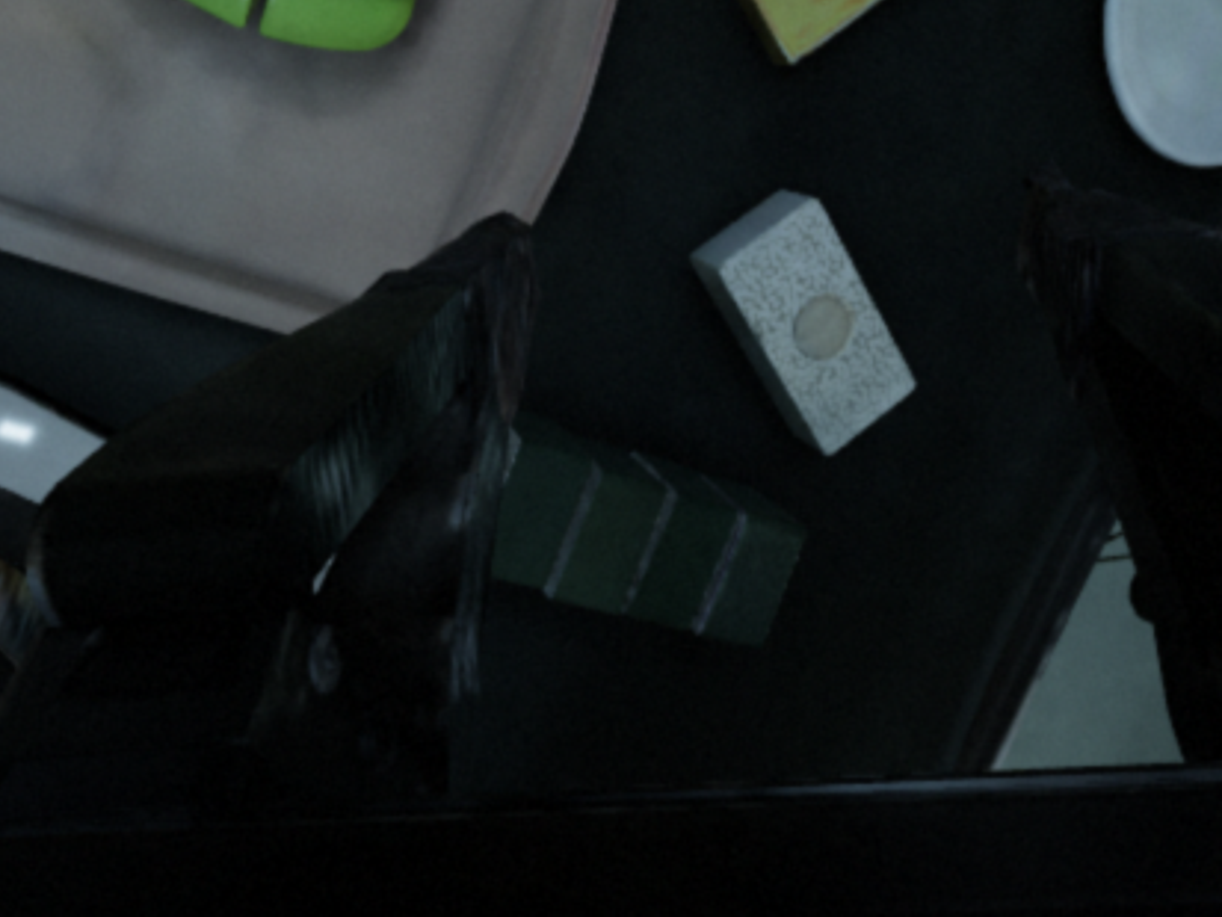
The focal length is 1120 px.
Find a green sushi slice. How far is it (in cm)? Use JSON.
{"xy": [750, 563], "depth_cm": 31.0}
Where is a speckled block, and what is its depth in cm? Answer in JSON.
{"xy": [853, 383], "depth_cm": 33.1}
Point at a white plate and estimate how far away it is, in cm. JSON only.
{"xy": [1193, 75], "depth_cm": 38.2}
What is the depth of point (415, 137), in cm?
28.7
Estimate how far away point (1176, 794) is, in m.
0.067
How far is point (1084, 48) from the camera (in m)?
0.366
